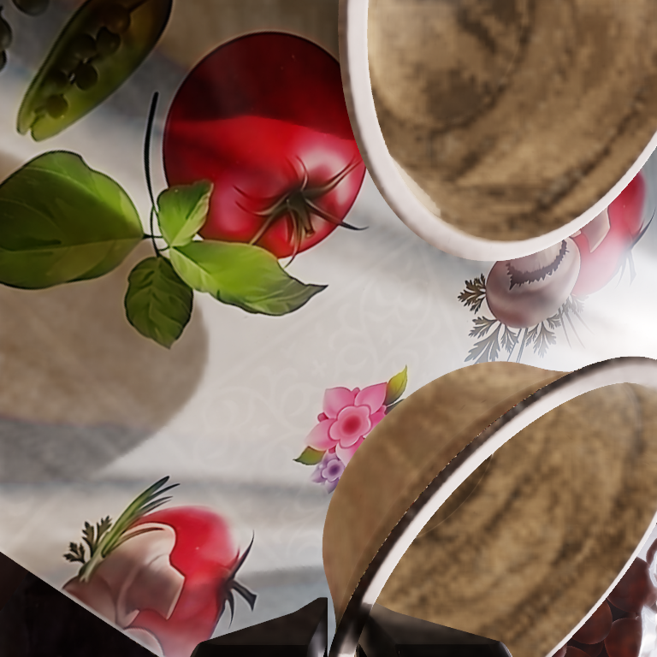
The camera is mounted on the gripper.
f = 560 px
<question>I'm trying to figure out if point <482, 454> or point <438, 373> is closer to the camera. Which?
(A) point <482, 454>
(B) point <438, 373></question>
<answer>(A)</answer>
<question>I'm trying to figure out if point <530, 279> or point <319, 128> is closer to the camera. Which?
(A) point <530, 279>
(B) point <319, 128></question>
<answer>(B)</answer>
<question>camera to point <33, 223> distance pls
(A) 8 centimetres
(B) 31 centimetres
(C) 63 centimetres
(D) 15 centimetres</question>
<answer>(D)</answer>
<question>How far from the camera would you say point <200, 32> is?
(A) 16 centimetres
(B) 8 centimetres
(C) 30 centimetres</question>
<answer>(A)</answer>
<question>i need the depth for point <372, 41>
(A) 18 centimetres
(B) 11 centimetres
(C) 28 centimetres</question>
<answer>(A)</answer>
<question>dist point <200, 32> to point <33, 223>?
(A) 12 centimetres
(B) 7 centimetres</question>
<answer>(B)</answer>
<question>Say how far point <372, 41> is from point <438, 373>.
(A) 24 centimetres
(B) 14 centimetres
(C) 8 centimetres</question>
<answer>(B)</answer>
